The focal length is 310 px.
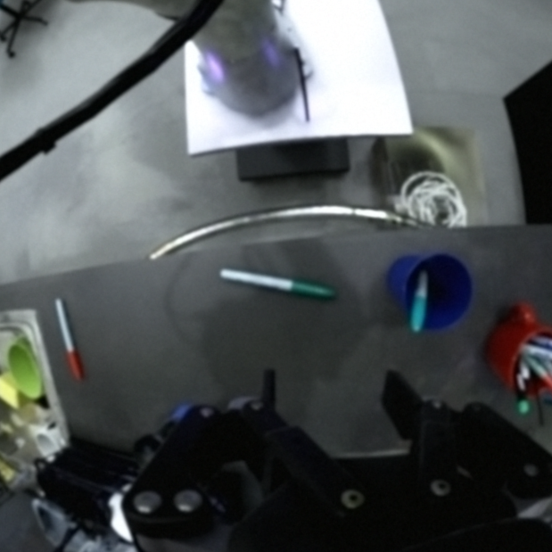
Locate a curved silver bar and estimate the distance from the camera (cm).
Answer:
[389, 218], 46.0 cm

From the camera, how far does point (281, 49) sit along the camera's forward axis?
341 millimetres

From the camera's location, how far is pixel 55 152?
1.348m

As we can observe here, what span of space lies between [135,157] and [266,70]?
1169mm

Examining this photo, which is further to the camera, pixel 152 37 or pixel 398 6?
pixel 152 37

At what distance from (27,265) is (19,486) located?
1.414 metres

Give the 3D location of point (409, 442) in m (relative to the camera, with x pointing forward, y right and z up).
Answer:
(0.392, 0.203, -0.246)

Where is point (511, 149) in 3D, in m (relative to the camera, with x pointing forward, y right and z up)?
(1.069, 1.074, 0.588)

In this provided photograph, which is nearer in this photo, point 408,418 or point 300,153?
point 408,418

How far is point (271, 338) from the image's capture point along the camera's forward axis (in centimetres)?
40.1

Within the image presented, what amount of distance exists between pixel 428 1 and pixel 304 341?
1.767m

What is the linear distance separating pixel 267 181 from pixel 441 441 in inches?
48.55

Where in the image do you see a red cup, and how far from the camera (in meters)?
(507, 342), 0.309 meters

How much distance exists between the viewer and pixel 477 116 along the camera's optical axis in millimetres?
1076

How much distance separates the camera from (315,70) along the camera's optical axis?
435mm

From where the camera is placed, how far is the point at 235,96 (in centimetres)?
41.2

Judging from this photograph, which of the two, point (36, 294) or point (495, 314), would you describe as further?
point (36, 294)

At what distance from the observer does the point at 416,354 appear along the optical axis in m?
0.379

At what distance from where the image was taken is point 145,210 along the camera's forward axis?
131.2 centimetres
